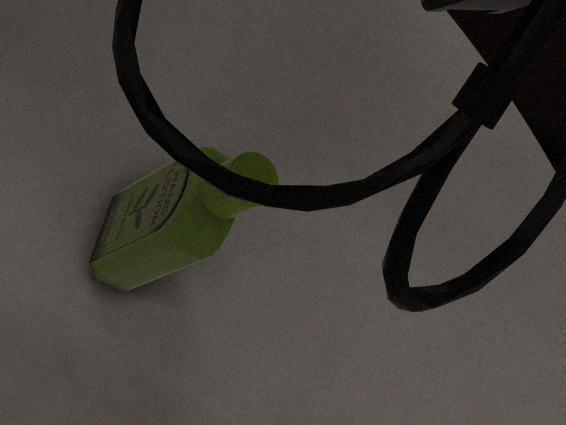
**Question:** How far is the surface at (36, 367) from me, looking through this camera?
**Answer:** 0.563 m

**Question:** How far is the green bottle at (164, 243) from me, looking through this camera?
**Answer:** 0.519 m

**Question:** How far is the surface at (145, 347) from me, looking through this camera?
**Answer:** 0.589 m

